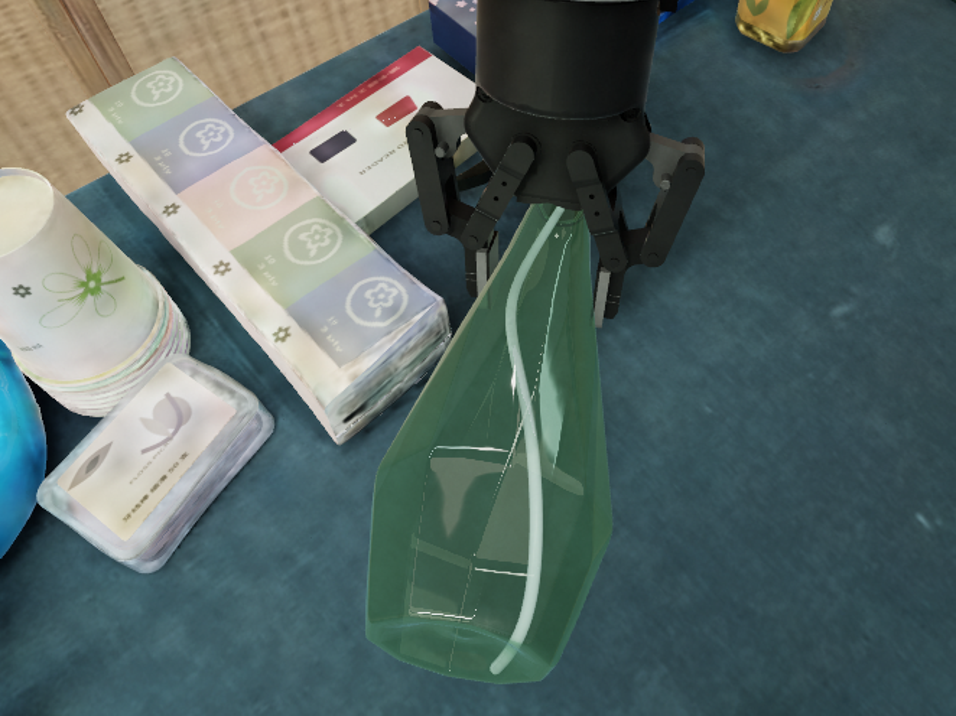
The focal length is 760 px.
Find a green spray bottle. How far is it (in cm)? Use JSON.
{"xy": [485, 557], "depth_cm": 25.9}
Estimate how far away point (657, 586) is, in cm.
35.4
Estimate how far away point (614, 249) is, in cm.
36.5
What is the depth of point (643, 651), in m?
0.340
